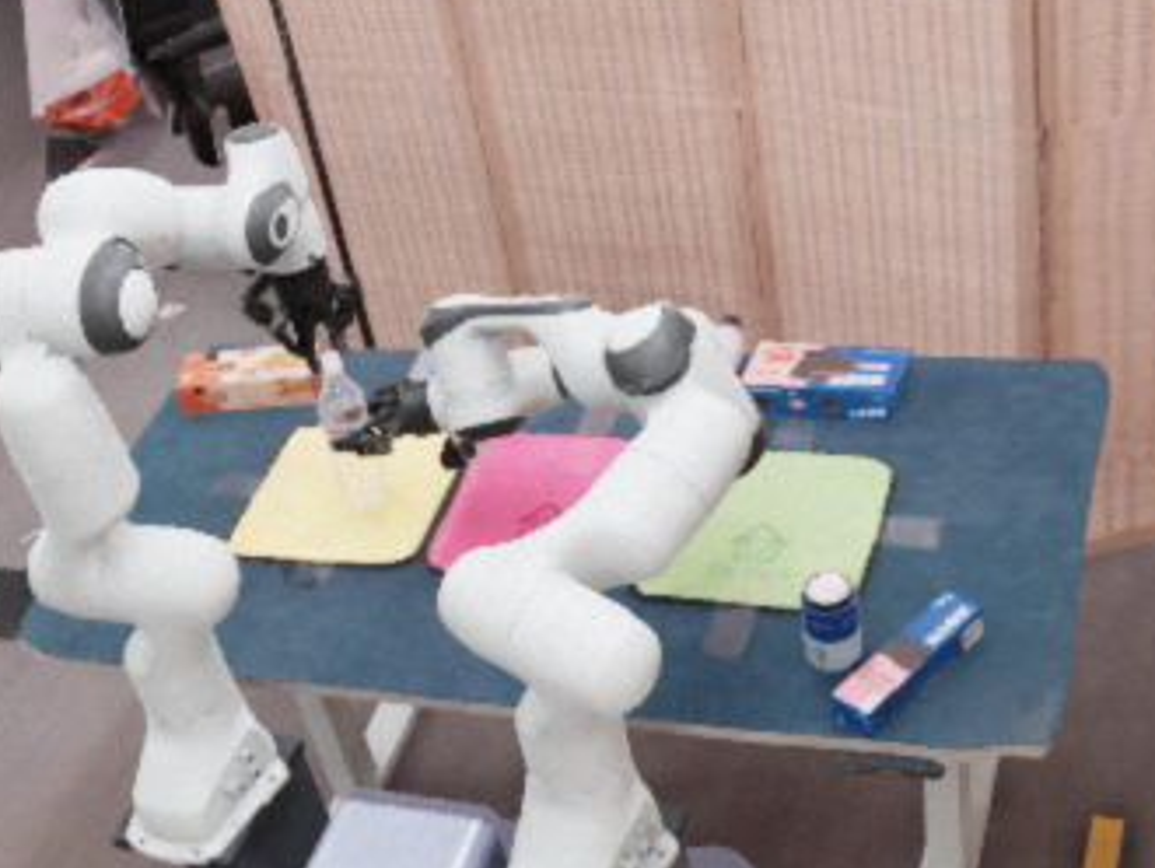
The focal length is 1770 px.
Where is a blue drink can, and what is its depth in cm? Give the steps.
Location: (841, 645)
Edge pixels: (831, 571), (831, 671)
Apparent size = 671 - 571 = 100 px
True size ~ 12.0 cm
Depth = focal length * true size / apparent size = 1770 * 12.0 / 100 = 212.4 cm
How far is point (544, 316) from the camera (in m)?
2.06
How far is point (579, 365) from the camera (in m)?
2.01
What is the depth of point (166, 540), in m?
1.92
